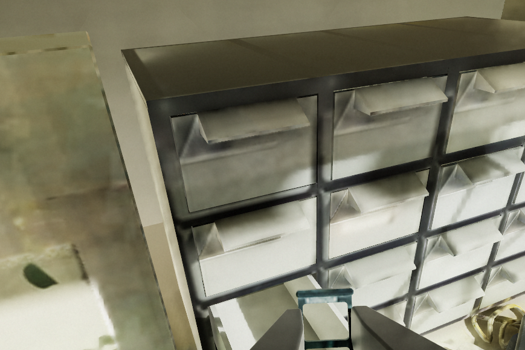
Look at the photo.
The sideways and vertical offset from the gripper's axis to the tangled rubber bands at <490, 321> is 11.0 cm right and 5.6 cm down.
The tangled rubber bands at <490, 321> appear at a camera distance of 22.3 cm.
